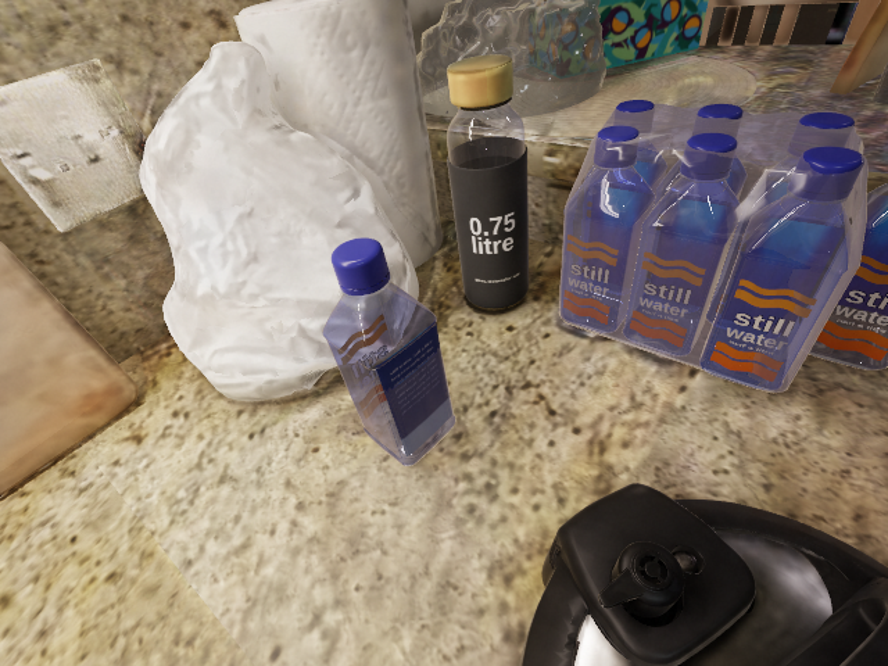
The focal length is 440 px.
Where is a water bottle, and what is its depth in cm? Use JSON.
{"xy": [393, 353], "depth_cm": 27.3}
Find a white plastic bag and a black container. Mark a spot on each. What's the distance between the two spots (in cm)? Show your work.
White plastic bag: pixel (249, 262), depth: about 37.1 cm
Black container: pixel (483, 181), depth: about 38.4 cm
Offset across the image: about 21.0 cm
Depth offset = 38.4 - 37.1 = 1.3 cm
Straight-line distance = sqrt(offset across the image^2 + depth offset^2) = sqrt(21.0^2 + 1.3^2) = 21.0 cm
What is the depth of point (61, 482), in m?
0.389
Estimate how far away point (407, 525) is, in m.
0.319
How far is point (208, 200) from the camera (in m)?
0.369
